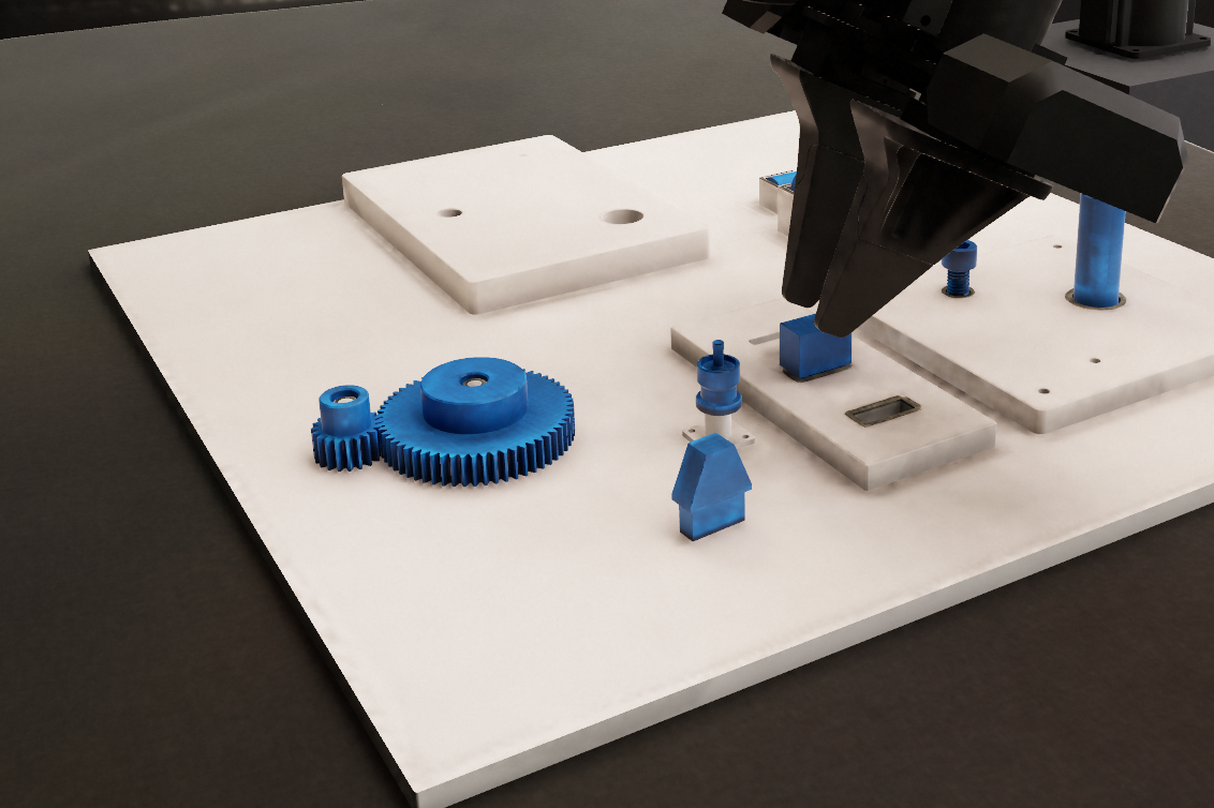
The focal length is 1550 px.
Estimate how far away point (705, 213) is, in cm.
68.0
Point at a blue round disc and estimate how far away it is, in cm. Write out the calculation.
Position in the image: (416, 429)
Edge pixels: (378, 431), (574, 411)
Apparent span = √((574 − 378)² + (431 − 411)²) = 197 px
True span ≈ 6.1 cm
Distance = focal length × true span / apparent span = 1550 × 6.1 / 197 = 48.0 cm
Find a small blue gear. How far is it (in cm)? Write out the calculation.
Position in the image: (346, 447)
Edge pixels: (346, 384), (346, 469)
Apparent span = 469 − 384 = 85 px
True span ≈ 2.6 cm
Distance = focal length × true span / apparent span = 1550 × 2.6 / 85 = 47.4 cm
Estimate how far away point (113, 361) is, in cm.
56.9
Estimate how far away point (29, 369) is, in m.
0.56
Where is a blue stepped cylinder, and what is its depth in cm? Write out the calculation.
Position in the image: (713, 394)
Edge pixels: (719, 339), (719, 415)
Apparent span = 415 − 339 = 76 px
True span ≈ 2.3 cm
Distance = focal length × true span / apparent span = 1550 × 2.3 / 76 = 46.9 cm
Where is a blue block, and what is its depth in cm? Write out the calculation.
Position in the image: (706, 461)
Edge pixels: (672, 499), (745, 470)
Apparent span = √((745 − 672)² + (499 − 470)²) = 79 px
True span ≈ 2.2 cm
Distance = focal length × true span / apparent span = 1550 × 2.2 / 79 = 43.2 cm
